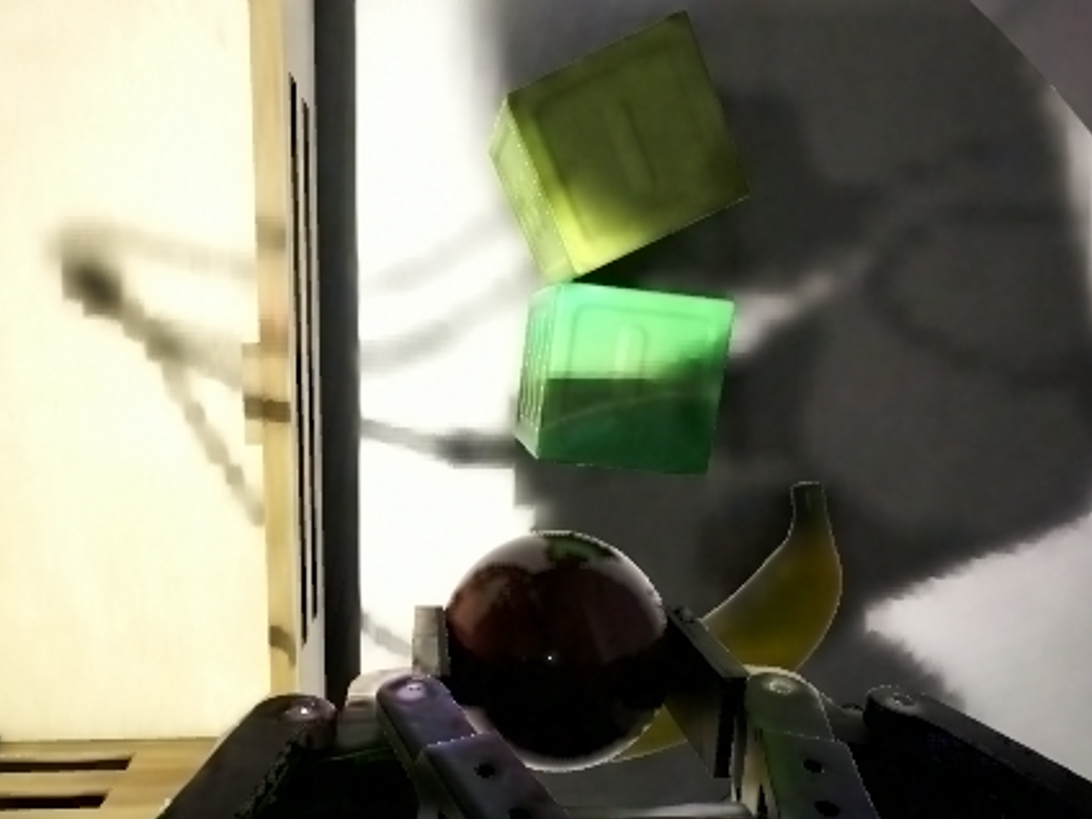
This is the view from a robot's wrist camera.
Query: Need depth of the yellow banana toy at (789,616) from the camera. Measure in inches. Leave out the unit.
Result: 9.5
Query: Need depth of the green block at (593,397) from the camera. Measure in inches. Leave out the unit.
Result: 7.8
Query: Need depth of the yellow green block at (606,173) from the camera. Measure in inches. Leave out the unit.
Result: 7.4
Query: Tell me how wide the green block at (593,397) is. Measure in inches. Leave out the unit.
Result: 2.6
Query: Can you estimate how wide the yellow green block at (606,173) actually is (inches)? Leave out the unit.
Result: 2.7
